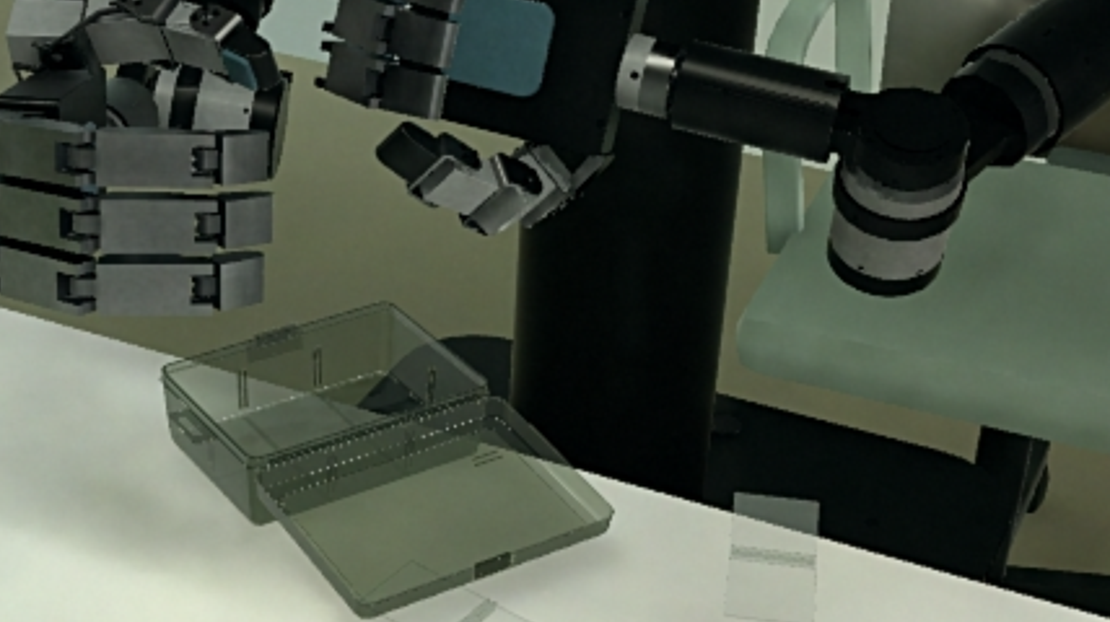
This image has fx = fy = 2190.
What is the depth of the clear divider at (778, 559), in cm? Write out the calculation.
True span ≈ 4.7 cm
Edges: (729, 555), (816, 563)
Span in the image = √((816 - 729)² + (563 - 555)²) = 87 px
Depth = focal length · true span / span in the image = 2190 · 4.7 / 87 = 118.3 cm
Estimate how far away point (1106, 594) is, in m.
2.263
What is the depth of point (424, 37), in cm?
116.5
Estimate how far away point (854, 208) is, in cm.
121.2
